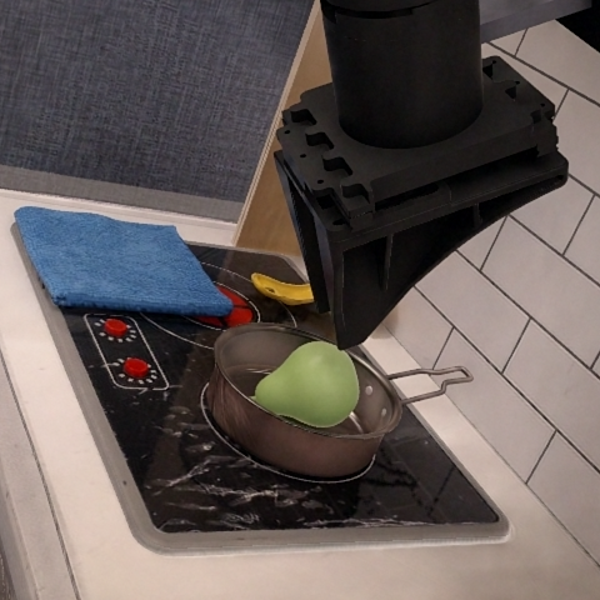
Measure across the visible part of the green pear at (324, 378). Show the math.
Actual span ≈ 4.2 cm
Endpoints: (287, 416), (348, 355)
Span in pixels = √((348 - 287)² + (416 - 355)²) = 86 px
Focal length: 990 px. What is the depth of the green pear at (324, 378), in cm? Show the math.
Distance from the camera = focal length · actual span / span in pixels = 990 · 4.2 / 86 = 48.3 cm
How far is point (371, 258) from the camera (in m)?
0.407
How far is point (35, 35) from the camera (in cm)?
67.0
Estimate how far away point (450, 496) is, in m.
0.478
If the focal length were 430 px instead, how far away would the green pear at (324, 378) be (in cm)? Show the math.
Distance from the camera = focal length · actual span / span in pixels = 430 · 4.2 / 86 = 21.0 cm
